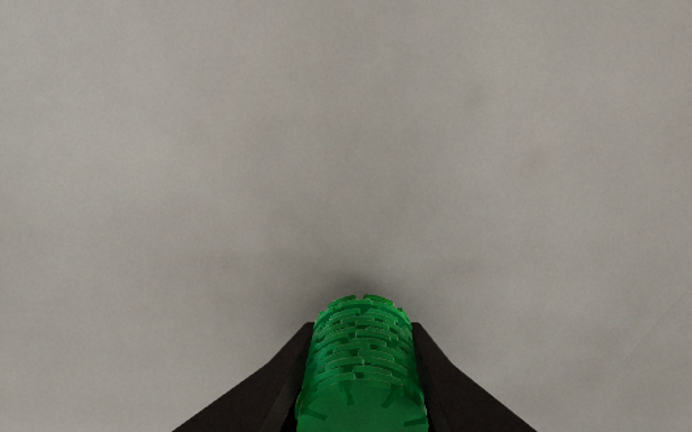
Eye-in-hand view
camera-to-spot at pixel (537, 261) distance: 15.4 cm
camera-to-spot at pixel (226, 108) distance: 13.4 cm
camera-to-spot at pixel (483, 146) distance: 13.6 cm
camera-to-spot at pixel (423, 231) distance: 15.0 cm
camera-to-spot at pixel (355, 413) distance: 11.1 cm
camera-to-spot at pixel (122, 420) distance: 19.7 cm
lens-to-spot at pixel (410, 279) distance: 15.9 cm
